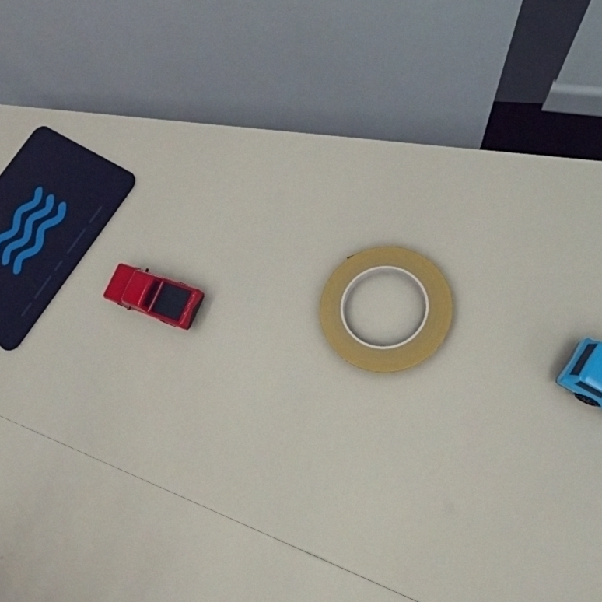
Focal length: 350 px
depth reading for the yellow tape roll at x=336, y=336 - 312 millimeters
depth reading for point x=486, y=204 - 325 millimeters
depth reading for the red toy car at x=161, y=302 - 364 millimeters
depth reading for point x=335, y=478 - 282 millimeters
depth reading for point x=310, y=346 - 327 millimeters
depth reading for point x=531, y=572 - 223 millimeters
